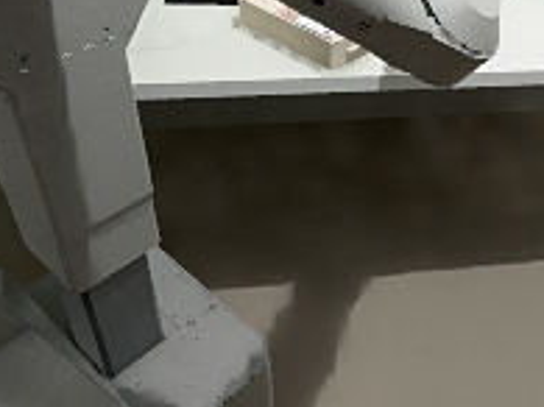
In camera coordinates, the cream open box at column 266, row 23 has a depth of 117.6 centimeters.
The range from the camera to pixel column 107, row 246 is 108.8 centimeters.
By my estimate, pixel column 486, row 210 is 189.5 centimeters from the camera.
Pixel column 202, row 104 lies at roughly 218.4 centimeters from the camera.
In this image, the depth of pixel column 283, row 57 is roughly 116.1 centimeters.
Along the camera's viewing axis, pixel column 9, row 121 is 87.9 centimeters out.
Pixel column 350, row 246 has a depth from the camera of 182.7 centimeters.
